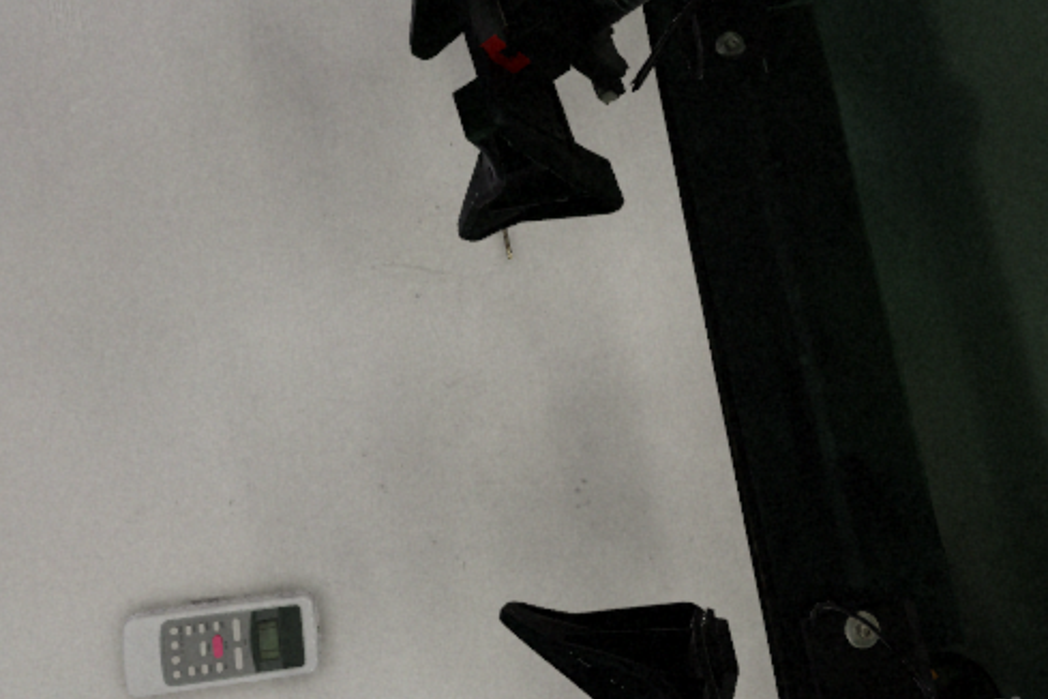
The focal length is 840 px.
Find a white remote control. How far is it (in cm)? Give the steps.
Position in the image: (153, 652)
Endpoints: (122, 657), (319, 629)
Span in the image = sqrt((319 - 122)^2 + (657 - 629)^2) = 199 px
True span: about 13.6 cm
Distance = focal length * true span / span in the image = 840 * 13.6 / 199 = 57.4 cm
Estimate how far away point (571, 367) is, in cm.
63.8
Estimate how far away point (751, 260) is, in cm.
66.0
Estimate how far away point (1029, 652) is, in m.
0.629
